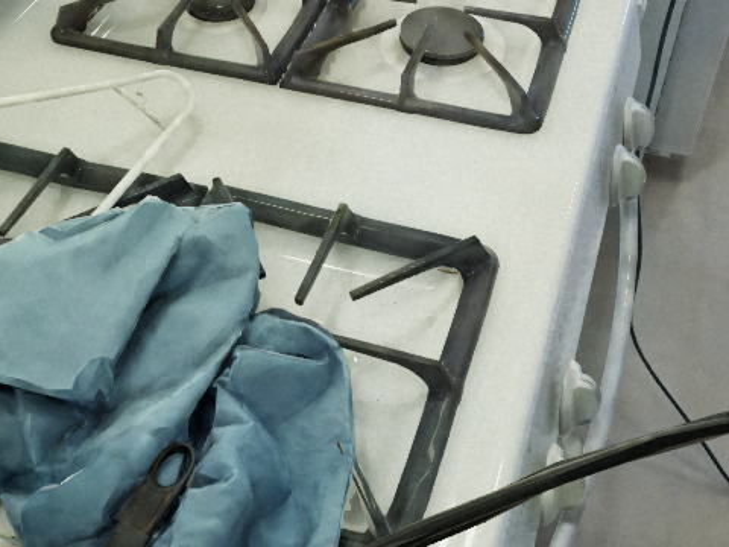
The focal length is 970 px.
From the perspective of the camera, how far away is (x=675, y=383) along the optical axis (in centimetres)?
176.1

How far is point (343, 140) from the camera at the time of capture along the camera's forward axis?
80.0 cm

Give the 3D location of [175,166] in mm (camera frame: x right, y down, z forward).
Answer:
(-152, -86, 779)

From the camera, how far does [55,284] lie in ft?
1.80

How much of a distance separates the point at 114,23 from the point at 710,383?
127.7 centimetres

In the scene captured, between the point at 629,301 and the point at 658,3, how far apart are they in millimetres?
1134

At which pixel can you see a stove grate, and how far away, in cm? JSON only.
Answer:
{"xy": [378, 236], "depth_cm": 71.5}

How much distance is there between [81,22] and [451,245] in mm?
448

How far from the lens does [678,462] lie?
1650mm

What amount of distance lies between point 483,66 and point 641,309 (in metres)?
1.11

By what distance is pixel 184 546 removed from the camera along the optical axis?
0.49 meters

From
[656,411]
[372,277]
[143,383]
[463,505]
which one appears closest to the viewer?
[463,505]

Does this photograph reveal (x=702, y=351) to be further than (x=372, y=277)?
Yes

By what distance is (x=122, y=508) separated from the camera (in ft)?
1.67

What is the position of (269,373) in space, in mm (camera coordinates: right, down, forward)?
(-56, 58, 570)

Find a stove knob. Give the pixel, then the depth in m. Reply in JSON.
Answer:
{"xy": [583, 401], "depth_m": 0.698}

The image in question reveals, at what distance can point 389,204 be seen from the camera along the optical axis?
0.75 m

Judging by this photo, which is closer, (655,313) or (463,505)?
(463,505)

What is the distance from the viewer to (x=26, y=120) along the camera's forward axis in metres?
0.82
